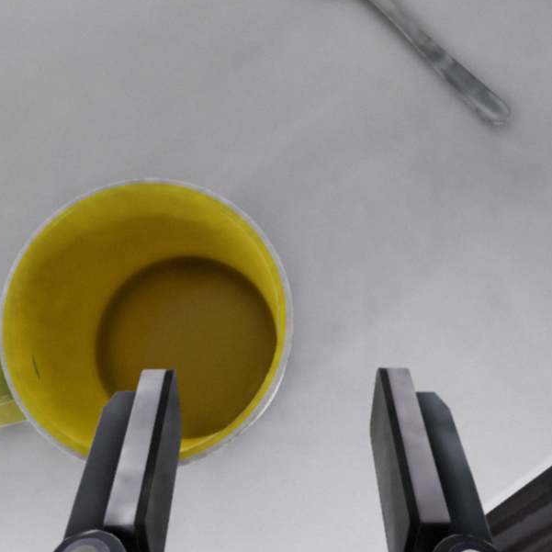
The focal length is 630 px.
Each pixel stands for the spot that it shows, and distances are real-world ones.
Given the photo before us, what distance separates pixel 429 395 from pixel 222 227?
0.097 metres

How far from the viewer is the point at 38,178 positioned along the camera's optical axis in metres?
0.282

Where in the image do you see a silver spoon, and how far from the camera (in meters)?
[491,103], 0.287 meters

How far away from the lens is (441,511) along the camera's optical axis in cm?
10.2

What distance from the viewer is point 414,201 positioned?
0.280 metres

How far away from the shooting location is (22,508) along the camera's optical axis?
10.03 inches

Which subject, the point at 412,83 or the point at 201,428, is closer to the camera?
the point at 201,428

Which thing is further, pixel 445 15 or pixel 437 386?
pixel 445 15

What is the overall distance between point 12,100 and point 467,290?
0.732ft

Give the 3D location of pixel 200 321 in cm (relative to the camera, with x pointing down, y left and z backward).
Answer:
(1.9, 3.2, -26.4)

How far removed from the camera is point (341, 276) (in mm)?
274

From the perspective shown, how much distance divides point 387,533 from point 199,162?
0.200m

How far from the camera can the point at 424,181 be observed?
0.282 m

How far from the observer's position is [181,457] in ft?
0.549

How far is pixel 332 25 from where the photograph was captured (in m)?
0.297

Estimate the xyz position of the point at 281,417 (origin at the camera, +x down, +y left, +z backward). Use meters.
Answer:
(0.059, -0.002, -0.262)

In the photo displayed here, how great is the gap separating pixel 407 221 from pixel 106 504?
7.98 inches

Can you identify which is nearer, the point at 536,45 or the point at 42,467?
the point at 42,467
